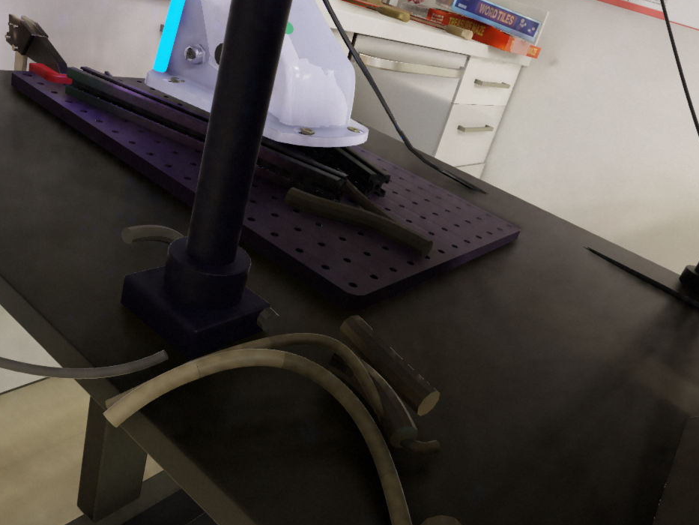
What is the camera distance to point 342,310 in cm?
38.9

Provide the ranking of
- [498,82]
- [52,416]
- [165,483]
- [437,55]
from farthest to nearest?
1. [498,82]
2. [437,55]
3. [52,416]
4. [165,483]

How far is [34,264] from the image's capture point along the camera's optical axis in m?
0.34

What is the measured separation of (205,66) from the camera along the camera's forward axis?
53.5cm

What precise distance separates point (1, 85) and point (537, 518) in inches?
23.59

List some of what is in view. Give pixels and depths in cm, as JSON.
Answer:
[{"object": "board game box", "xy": [471, 5], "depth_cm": 181.3}, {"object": "drawer", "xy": [459, 145], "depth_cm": 211.4}]

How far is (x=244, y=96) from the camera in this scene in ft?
0.91

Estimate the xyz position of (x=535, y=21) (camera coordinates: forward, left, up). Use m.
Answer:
(1.841, -0.577, 0.747)

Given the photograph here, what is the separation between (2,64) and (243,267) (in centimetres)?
72.3

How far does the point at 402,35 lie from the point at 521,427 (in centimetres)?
132.6

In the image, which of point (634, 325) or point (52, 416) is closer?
point (634, 325)

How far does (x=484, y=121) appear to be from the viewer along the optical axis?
85.80 inches

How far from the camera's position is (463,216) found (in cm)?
59.9

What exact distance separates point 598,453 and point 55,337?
29.4 cm

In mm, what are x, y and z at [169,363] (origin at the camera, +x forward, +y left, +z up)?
(298, 88, -50)

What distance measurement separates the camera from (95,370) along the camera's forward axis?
0.27 metres

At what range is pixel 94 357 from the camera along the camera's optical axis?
0.942 feet

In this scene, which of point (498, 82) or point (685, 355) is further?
point (498, 82)
